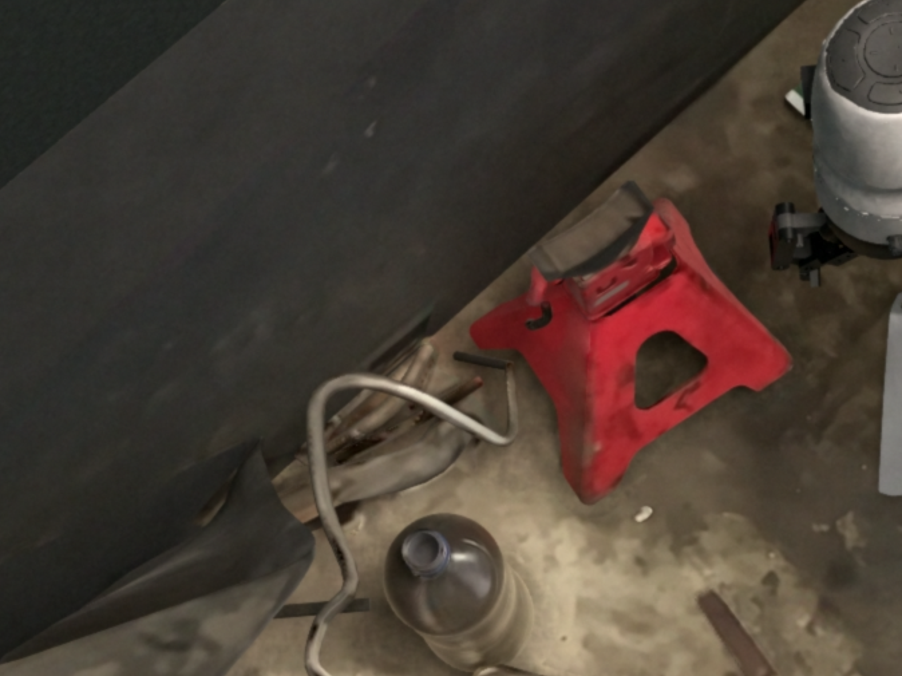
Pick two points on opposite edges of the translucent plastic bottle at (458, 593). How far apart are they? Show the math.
True span: about 7.9 cm
Edge pixels: (419, 633), (500, 551)
Span in pixels = sqrt((500 - 419)^2 + (633 - 551)^2) = 115 px
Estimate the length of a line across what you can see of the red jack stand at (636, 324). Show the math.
True span: about 16.0 cm
Edge pixels: (544, 387), (714, 271)
Span in pixels = sqrt((714 - 544)^2 + (387 - 271)^2) = 206 px
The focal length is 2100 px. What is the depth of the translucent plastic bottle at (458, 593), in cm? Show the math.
Distance from the camera = focal length * true span / span in pixels = 2100 * 7.9 / 115 = 144.3 cm
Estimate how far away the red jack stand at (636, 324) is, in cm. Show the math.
Distance from the camera = focal length * true span / span in pixels = 2100 * 16.0 / 206 = 163.1 cm
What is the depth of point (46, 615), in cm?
155.3
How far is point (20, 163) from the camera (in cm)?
111.1
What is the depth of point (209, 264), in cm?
134.8
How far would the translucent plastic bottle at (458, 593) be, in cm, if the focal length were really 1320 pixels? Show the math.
Distance from the camera = focal length * true span / span in pixels = 1320 * 7.9 / 115 = 90.7 cm
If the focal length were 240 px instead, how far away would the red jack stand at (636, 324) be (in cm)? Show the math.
Distance from the camera = focal length * true span / span in pixels = 240 * 16.0 / 206 = 18.6 cm
